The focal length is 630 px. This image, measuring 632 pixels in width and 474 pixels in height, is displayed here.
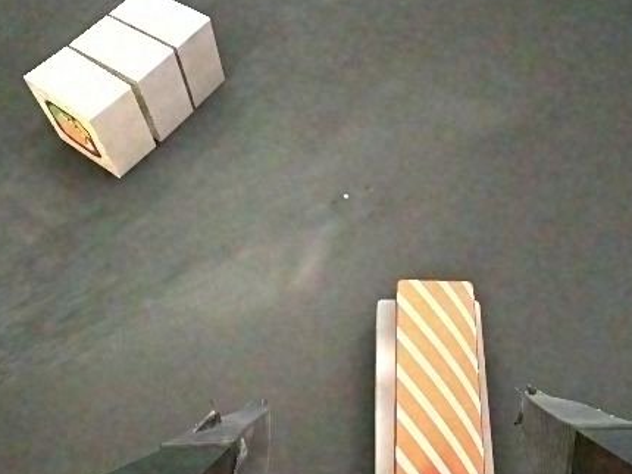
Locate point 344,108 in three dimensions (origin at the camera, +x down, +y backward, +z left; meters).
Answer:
(-0.059, -0.288, -0.014)

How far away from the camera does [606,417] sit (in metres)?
0.116

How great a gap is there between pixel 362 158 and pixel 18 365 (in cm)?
15.1

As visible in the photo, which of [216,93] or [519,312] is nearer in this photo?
[519,312]

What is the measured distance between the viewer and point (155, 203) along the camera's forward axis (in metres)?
0.267

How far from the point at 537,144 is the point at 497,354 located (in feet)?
0.330

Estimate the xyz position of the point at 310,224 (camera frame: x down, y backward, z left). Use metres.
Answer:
(-0.005, -0.258, 0.001)

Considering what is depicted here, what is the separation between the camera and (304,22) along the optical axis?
1.044 ft

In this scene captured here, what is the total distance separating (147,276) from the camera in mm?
250

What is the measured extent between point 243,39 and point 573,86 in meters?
0.161

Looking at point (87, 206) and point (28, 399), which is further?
point (87, 206)

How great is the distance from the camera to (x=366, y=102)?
28.9 centimetres

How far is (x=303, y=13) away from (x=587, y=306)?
0.650 ft

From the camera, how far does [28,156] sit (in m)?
0.283

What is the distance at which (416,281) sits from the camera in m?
0.204

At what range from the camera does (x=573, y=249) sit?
24.4 centimetres

